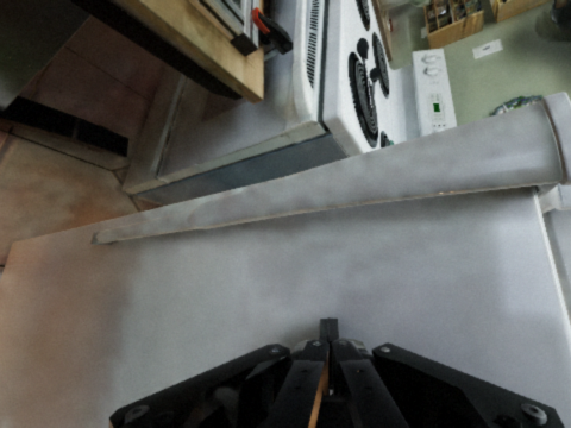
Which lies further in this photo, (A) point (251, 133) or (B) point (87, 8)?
(A) point (251, 133)

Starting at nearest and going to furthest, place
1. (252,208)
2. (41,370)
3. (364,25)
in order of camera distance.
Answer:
(252,208) → (41,370) → (364,25)

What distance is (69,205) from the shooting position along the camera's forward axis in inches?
33.31

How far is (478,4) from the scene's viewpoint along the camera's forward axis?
3.012 feet

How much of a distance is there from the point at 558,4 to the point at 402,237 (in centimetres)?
88.5

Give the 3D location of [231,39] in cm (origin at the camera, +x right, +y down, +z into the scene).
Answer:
(-9.2, -33.0, 46.0)

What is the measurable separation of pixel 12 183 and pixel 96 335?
2.249ft

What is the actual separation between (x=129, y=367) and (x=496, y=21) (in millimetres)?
1687

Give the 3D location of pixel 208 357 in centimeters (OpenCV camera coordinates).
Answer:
(-6.1, 12.4, 21.2)

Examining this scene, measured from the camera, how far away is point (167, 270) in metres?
0.282

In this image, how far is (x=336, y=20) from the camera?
50.3 cm

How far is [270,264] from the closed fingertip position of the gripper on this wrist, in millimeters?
71

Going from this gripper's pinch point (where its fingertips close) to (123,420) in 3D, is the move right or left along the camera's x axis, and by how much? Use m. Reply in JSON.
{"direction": "left", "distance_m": 0.073}

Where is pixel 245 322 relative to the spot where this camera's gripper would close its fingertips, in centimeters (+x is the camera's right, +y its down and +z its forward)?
(-5.9, 1.2, 5.1)

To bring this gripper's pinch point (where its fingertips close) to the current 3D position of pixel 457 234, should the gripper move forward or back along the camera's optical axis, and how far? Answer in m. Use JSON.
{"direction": "back", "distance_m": 0.031}

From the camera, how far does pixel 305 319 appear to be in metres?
0.162

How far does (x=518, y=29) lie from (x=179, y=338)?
1.590 meters

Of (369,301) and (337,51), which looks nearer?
(369,301)

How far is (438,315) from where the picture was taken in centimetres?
11.2

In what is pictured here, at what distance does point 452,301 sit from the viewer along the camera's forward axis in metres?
0.109

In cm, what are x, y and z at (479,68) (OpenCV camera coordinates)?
(89.6, -66.4, 89.6)

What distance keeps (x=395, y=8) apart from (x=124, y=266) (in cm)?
188.0

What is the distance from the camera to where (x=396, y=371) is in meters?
0.082

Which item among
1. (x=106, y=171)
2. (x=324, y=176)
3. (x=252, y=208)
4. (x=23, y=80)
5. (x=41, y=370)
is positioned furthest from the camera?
(x=106, y=171)

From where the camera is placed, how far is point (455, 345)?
10.5cm

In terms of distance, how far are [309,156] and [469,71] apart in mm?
1014
